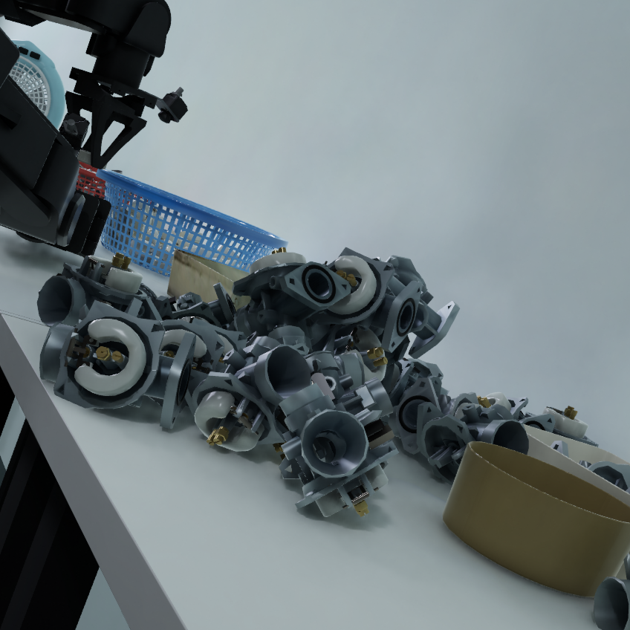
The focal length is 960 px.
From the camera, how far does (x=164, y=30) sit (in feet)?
3.689

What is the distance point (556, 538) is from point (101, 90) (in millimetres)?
783

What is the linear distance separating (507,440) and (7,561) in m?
0.408

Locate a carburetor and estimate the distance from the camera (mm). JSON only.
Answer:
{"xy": [303, 287], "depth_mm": 666}

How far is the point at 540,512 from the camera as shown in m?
0.540

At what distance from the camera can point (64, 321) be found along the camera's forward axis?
60.9 cm

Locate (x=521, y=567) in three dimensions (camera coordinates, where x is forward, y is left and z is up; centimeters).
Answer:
(54.4, -11.6, -14.3)

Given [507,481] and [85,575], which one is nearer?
[507,481]

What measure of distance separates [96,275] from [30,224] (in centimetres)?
31.3

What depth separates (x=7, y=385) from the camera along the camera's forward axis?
8.092ft

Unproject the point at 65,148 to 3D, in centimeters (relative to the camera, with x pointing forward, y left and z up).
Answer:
(89.3, 23.2, 15.5)

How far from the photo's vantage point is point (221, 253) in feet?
4.109

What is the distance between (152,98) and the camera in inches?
44.38

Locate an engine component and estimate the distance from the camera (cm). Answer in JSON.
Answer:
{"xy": [112, 374], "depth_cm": 54.6}

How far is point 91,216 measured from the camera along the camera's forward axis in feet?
3.415

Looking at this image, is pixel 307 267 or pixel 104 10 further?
pixel 104 10

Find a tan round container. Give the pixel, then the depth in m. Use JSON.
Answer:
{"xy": [585, 545], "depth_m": 0.541}

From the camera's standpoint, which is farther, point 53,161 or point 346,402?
point 53,161

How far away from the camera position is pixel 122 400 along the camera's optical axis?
535 millimetres

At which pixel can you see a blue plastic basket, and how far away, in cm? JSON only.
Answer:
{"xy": [241, 231], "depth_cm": 123.2}

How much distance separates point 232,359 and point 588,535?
0.738 ft
